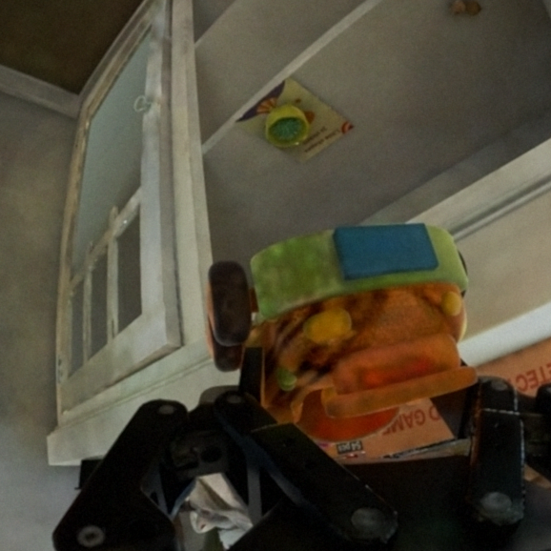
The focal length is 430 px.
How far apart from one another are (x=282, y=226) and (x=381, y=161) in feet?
0.767

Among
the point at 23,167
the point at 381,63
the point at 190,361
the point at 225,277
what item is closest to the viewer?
the point at 225,277

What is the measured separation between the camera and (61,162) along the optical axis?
1.081 m

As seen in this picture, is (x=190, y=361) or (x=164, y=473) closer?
(x=164, y=473)

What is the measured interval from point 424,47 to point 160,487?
56.0 cm

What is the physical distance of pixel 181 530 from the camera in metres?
0.821

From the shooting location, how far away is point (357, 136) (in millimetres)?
623

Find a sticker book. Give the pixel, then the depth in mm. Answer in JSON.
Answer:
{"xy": [320, 129], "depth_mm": 594}

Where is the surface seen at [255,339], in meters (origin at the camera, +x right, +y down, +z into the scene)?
(-0.008, 0.025, 0.169)

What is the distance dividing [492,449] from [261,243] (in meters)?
0.798

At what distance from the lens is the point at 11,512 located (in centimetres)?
64.2

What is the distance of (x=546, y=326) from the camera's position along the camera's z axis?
0.260 meters

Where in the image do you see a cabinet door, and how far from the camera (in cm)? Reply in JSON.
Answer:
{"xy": [119, 173], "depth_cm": 76.1}

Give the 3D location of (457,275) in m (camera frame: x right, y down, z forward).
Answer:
(0.058, 0.000, 0.130)

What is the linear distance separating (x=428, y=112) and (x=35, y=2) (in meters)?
1.047

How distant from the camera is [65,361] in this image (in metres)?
0.798

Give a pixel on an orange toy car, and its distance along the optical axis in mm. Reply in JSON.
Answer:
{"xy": [336, 344], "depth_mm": 118}

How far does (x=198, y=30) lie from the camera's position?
3.203ft

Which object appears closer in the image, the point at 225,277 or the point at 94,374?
the point at 225,277

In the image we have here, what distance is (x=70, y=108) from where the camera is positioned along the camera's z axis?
115.4 centimetres

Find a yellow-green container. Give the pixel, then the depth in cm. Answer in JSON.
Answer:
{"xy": [288, 109], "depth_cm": 52.7}
